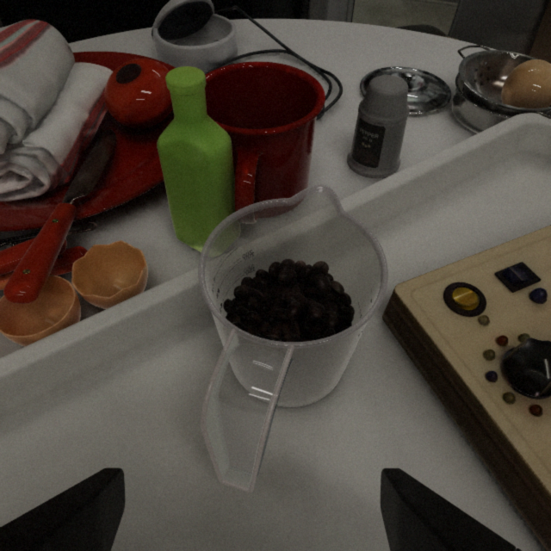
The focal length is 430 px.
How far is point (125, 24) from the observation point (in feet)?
2.834

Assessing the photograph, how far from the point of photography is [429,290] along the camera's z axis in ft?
0.807

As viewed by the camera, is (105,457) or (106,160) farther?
(106,160)

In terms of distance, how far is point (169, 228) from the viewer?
32.6cm

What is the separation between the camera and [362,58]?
490 mm

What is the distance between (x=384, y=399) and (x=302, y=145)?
0.171 m

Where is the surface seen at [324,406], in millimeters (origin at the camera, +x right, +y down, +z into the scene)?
(27, 72, 235)

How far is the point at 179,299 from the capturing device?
254mm

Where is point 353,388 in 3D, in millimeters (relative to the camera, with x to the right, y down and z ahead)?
(44, 64, 242)

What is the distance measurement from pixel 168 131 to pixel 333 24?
1.321 ft

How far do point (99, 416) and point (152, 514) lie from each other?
0.060 m

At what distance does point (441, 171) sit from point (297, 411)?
0.690ft

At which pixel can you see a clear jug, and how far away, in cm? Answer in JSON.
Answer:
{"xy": [314, 370], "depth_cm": 19.0}

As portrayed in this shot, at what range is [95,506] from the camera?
0.085 metres

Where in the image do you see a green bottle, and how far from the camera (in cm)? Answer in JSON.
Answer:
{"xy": [190, 205], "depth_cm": 27.3}

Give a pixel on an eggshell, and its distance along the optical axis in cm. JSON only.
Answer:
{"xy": [98, 269], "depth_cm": 28.0}

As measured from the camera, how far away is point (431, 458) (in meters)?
0.219

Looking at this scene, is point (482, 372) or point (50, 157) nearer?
point (482, 372)

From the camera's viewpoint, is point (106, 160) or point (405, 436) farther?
point (106, 160)

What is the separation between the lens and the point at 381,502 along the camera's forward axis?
99 mm
